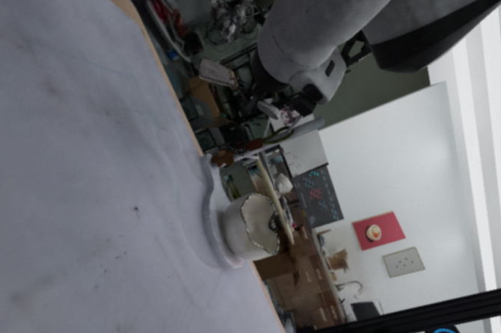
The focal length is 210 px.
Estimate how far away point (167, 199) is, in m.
0.287
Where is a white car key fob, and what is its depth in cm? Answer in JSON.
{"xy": [208, 69], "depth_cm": 41.6}
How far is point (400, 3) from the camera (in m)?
0.208
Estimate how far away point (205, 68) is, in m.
0.414
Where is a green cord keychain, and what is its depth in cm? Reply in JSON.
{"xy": [224, 157], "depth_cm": 44.2}
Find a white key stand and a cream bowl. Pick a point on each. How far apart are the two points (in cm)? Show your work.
White key stand: at (209, 205), depth ≈ 37.3 cm
Cream bowl: at (238, 226), depth ≈ 35.7 cm
Offset in the image plane ≈ 6.4 cm
Depth offset = 37.3 − 35.7 = 1.6 cm
Straight-line distance = √(offset in the image plane² + depth offset²) = √(6.4² + 1.6²) = 6.6 cm
